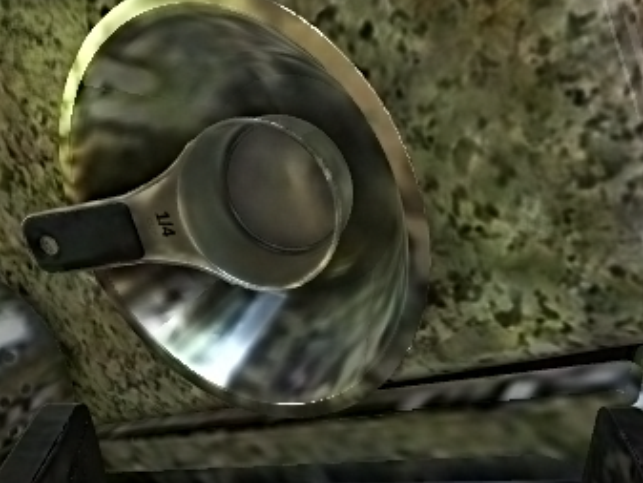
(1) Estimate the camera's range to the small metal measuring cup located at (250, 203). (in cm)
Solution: ~24.9cm
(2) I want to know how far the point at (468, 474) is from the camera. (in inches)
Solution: ~9.8in
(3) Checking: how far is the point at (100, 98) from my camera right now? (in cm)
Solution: ~22.4cm
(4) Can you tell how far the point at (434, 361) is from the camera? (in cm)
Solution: ~25.0cm
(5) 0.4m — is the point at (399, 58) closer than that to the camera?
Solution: yes
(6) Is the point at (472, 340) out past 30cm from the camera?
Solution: no
